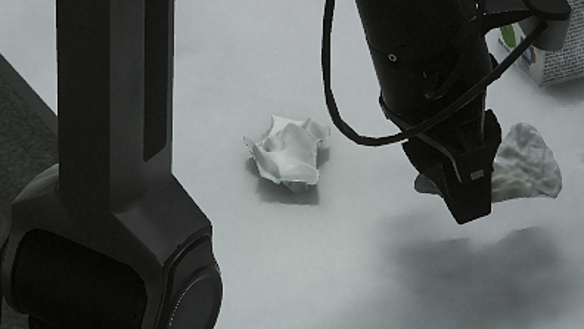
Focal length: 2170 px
Query: Need the closer of pixel (359,3) and the white crumpled tissue near (289,137) to the camera. Answer in a sentence.
Result: From the camera's viewpoint, the closer of pixel (359,3) and the white crumpled tissue near (289,137) is pixel (359,3).
Query: Need the closer of pixel (254,90) and pixel (447,105) to the camera. Answer in a sentence.
Result: From the camera's viewpoint, the closer of pixel (254,90) and pixel (447,105) is pixel (447,105).
Query: Need the closer of pixel (509,109) and pixel (434,127) to the camera. Answer in a sentence.
Result: From the camera's viewpoint, the closer of pixel (509,109) and pixel (434,127) is pixel (434,127).
Query: What's the z-distance of pixel (314,285) from the camera? Answer in a sentence.
Result: In this image, the depth of pixel (314,285) is roughly 1.31 metres.
Query: How much is the distance from the white crumpled tissue near (289,137) to pixel (568,179)? Answer in a sentence.
Result: As the crow flies, the white crumpled tissue near (289,137) to pixel (568,179) is 0.18 metres.
Query: What's the 3D distance pixel (359,3) to pixel (314,285)? Answer in a sentence.
Result: The actual distance between pixel (359,3) and pixel (314,285) is close to 0.19 metres.
Query: So how far away from us is pixel (568,179) in this picture? Answer in a sentence.
Result: The camera sees pixel (568,179) at a depth of 1.40 metres.
Query: Estimate how far pixel (434,127) lies from pixel (509,109) in the physical scene. Answer in a sentence.
Result: The estimated distance from pixel (434,127) to pixel (509,109) is 0.23 metres.
